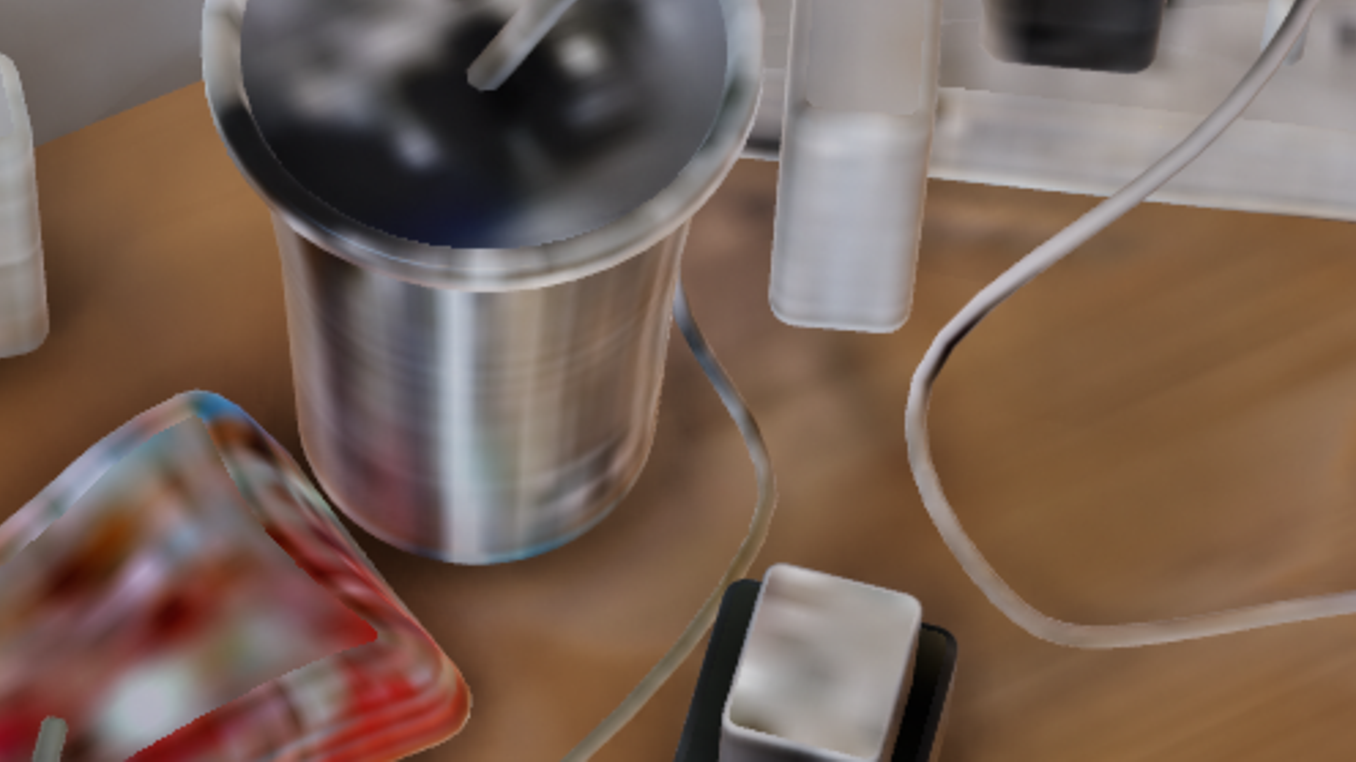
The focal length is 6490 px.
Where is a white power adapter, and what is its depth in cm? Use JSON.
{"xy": [862, 94], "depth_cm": 105.6}
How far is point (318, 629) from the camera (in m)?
1.064
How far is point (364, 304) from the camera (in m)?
1.036
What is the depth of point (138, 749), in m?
1.049
